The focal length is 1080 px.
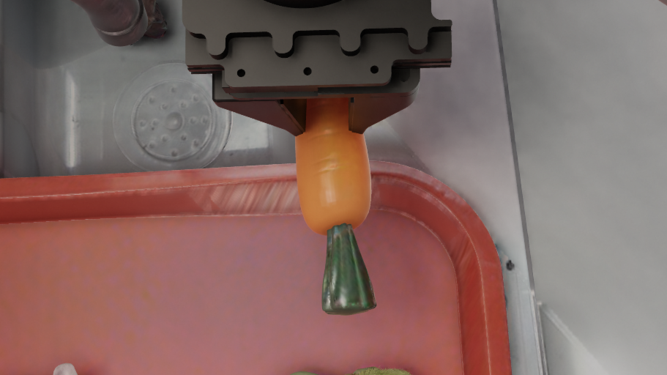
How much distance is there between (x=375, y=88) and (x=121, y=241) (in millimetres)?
192

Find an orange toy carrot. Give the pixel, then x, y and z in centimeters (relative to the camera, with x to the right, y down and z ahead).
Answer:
(330, 171), at (-0.1, -0.6, 38.8)

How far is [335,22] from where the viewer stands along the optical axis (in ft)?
1.049

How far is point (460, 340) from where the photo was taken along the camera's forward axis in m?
0.473

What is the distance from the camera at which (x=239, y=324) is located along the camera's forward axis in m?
0.473

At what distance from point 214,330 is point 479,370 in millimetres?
116

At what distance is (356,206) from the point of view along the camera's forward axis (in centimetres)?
38.9

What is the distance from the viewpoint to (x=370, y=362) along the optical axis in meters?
0.469

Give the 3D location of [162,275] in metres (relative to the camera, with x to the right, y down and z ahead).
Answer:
(-0.076, 0.039, 0.478)

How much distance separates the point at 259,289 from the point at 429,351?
0.261 ft

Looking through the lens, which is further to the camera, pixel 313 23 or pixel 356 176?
pixel 356 176

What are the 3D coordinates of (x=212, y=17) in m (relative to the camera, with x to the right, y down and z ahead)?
(-0.036, -0.050, 0.322)

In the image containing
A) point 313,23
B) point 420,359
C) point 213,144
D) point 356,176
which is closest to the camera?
point 313,23

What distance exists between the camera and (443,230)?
1.580 feet

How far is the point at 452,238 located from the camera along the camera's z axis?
47.9 centimetres

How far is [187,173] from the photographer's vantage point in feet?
1.563

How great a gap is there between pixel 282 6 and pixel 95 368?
21.5cm
